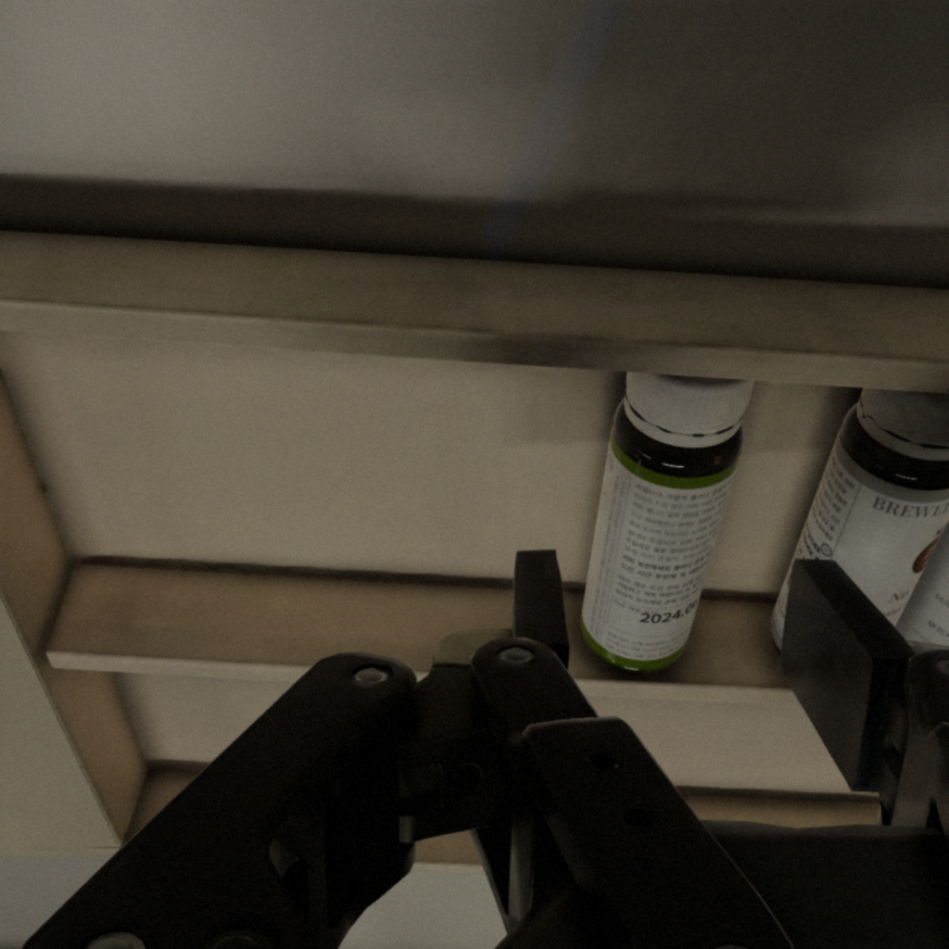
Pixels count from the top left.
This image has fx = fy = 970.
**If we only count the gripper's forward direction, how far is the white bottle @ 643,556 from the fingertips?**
1.3 cm

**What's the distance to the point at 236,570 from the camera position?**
22.6 cm

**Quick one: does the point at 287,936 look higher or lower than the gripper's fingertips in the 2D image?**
lower

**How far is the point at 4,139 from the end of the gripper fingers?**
13.7 cm

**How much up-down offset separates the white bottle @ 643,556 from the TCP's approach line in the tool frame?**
up 0.3 cm

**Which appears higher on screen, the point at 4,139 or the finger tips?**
the point at 4,139

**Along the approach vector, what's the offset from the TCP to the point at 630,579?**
1.7 cm

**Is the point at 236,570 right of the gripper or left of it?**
left

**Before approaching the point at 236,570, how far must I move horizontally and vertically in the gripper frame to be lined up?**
left 9.1 cm, down 1.6 cm

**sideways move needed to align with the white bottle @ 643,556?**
left 0.2 cm

